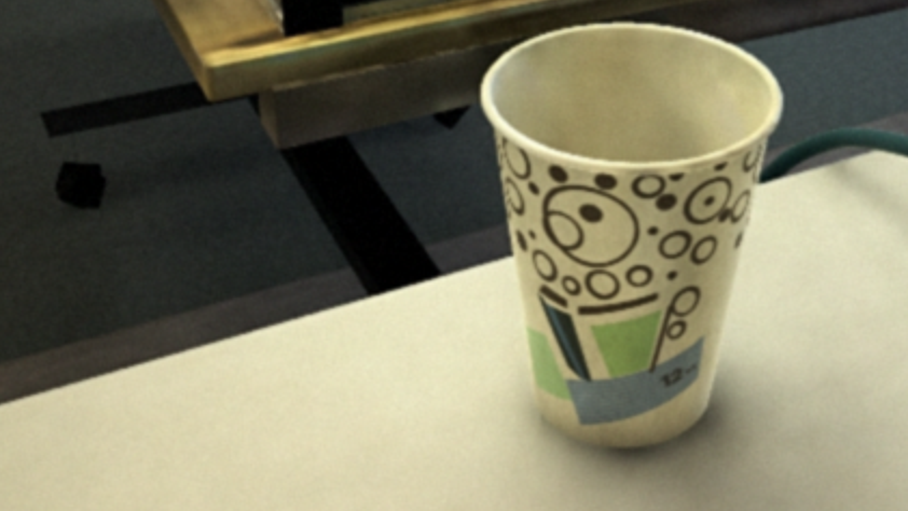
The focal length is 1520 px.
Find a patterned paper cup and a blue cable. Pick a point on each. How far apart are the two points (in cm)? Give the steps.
Patterned paper cup: pixel (635, 257), depth ~ 43.6 cm
Blue cable: pixel (848, 136), depth ~ 61.7 cm
Offset in the image plane ~ 9.0 cm
Depth offset = 61.7 - 43.6 = 18.1 cm
Distance = sqrt(offset in the image plane**2 + depth offset**2) = sqrt(9.0**2 + 18.1**2) = 20.2 cm
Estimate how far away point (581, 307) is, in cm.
45.1
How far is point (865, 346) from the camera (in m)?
0.533
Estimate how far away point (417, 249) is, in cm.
178.9
